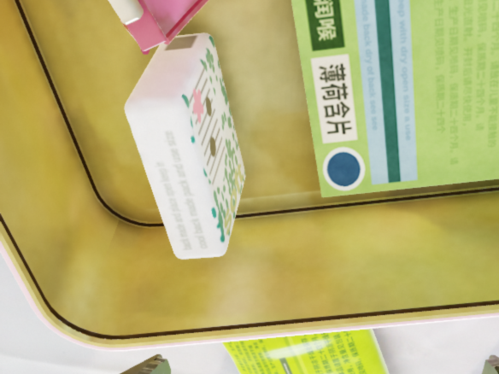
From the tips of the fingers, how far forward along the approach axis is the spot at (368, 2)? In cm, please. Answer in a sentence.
Counting only the direction the gripper points, the spot at (368, 2) is ahead of the jaw tips by 1.7 centimetres.
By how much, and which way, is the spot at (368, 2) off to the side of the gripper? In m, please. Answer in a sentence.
The horizontal offset in the image from the tool tip to the spot at (368, 2) is 0.012 metres right.
